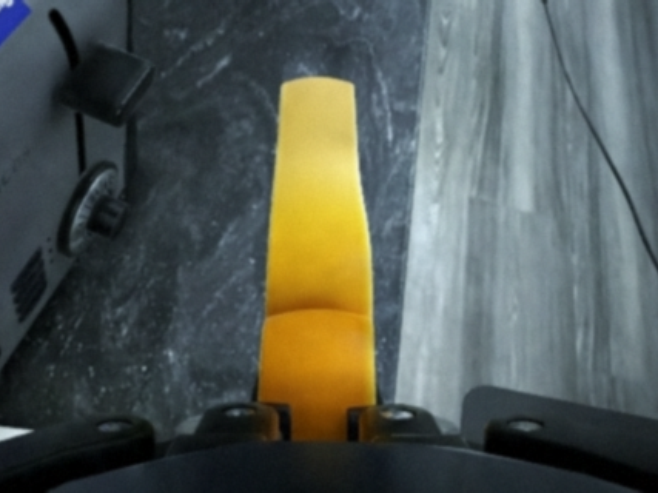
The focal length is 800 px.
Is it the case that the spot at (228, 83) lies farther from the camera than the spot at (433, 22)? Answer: no
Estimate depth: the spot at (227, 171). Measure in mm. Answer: about 485 millimeters
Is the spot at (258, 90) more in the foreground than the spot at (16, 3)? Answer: no
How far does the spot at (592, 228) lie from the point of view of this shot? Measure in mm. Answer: about 1676 millimeters
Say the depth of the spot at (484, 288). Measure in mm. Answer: about 1539 millimeters
